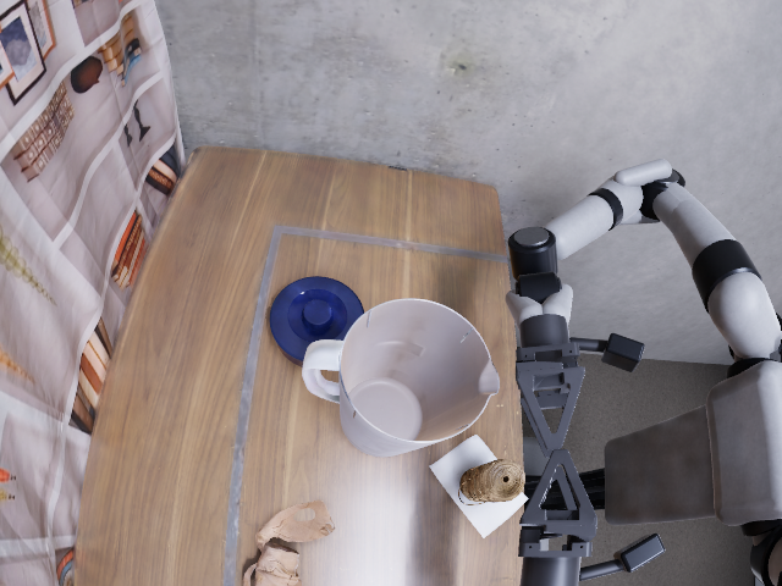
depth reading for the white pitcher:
0.56 m.
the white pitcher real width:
0.19 m.
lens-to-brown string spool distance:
0.53 m.
